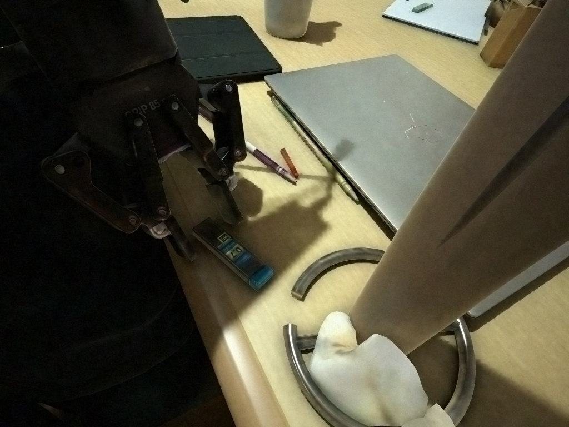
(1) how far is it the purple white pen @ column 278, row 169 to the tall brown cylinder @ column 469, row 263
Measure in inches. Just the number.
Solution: 8.6
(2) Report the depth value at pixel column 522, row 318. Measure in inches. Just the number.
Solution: 9.5
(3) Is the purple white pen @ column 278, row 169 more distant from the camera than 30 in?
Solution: No
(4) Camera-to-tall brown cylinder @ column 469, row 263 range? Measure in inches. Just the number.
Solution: 4.5
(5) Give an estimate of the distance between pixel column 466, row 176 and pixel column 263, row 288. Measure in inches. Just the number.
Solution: 6.7
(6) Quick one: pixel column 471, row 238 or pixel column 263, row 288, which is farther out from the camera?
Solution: pixel column 263, row 288
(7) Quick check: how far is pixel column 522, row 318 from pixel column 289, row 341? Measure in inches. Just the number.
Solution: 7.4
